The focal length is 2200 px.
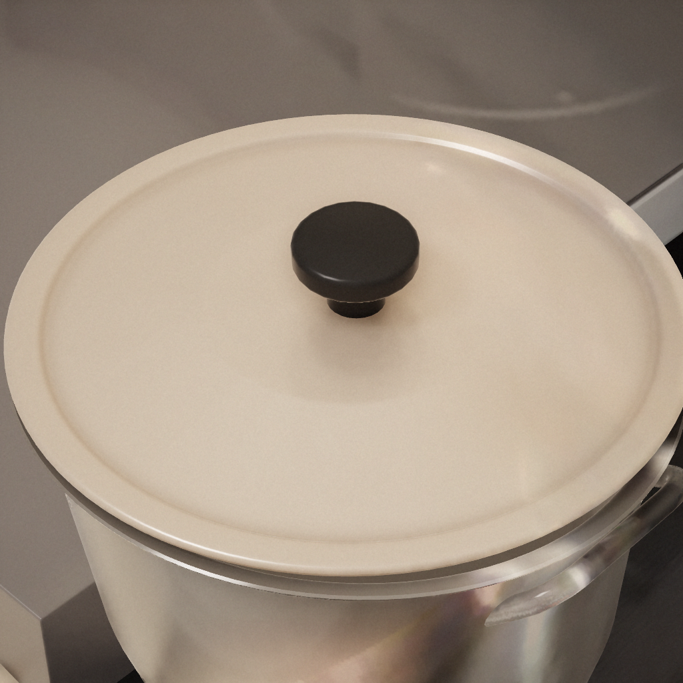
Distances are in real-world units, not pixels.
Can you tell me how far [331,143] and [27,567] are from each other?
167 millimetres

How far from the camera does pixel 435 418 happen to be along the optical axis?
0.556m

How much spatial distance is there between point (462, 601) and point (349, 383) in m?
0.065

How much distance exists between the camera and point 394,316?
581 mm

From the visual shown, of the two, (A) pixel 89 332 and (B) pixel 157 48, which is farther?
(B) pixel 157 48

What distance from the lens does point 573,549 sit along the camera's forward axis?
0.534m

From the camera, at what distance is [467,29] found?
91.2 centimetres

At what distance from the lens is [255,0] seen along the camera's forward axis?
930mm

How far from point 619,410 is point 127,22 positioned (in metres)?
0.418

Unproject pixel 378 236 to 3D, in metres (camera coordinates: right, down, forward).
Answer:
(0.010, -0.027, 0.571)

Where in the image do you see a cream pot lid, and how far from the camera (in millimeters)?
[299, 288], 590 millimeters

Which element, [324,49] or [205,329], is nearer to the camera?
[205,329]

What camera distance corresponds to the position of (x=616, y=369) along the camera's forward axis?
0.575 meters

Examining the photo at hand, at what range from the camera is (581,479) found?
545mm

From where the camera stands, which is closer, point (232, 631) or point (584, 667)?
point (232, 631)

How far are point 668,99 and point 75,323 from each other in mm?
360

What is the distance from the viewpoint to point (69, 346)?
0.584 meters

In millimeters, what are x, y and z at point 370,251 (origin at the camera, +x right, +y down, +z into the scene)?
(7, -23, 567)
